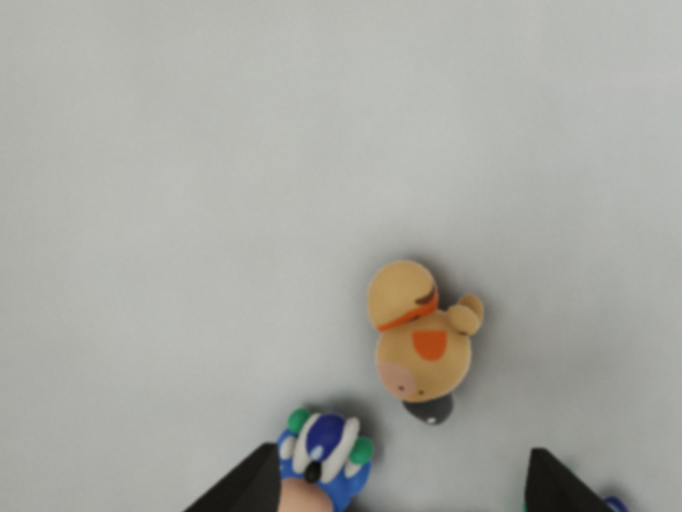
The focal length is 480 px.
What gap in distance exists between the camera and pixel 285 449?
7.22 inches

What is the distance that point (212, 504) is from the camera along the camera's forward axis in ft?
0.264

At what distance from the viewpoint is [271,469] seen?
100mm

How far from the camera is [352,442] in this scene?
0.174 metres

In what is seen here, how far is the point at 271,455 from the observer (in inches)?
3.93

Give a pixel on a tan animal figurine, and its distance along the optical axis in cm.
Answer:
(422, 366), 15.1 cm

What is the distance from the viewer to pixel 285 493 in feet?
0.587

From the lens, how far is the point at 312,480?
17.9cm
